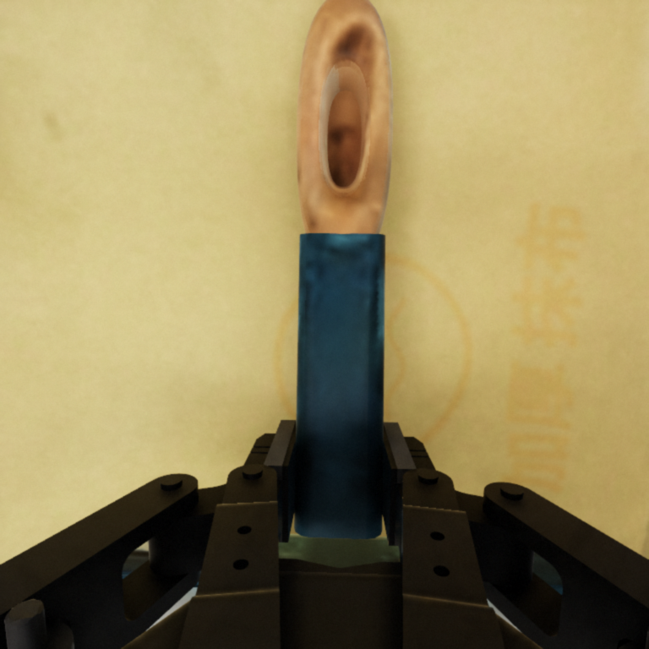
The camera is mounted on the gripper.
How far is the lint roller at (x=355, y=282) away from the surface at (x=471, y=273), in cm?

5.0 centimeters

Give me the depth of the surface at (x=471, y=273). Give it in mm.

157 millimeters

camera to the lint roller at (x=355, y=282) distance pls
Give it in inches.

5.2 inches

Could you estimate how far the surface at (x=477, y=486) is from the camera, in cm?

16.1 centimeters

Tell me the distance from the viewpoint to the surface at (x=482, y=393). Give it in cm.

15.8 centimeters

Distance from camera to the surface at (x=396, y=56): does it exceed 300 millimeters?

No

